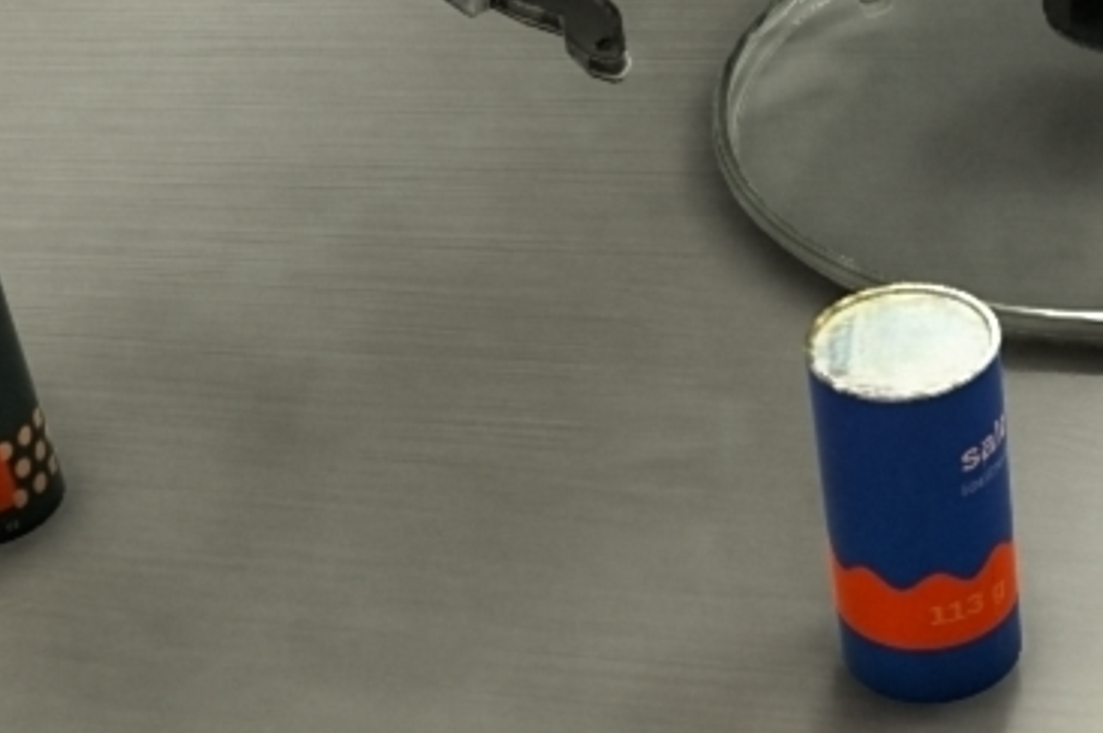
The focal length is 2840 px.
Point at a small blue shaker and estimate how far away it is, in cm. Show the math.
Position in the image: (906, 629)
Edges: (897, 285), (927, 702)
Apparent span = sqrt((927 - 897)^2 + (702 - 285)^2) = 418 px
Actual span: about 9.5 cm
Depth = focal length * actual span / apparent span = 2840 * 9.5 / 418 = 64.5 cm
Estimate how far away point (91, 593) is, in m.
0.739
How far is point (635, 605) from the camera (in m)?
0.685
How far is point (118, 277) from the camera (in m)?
0.856
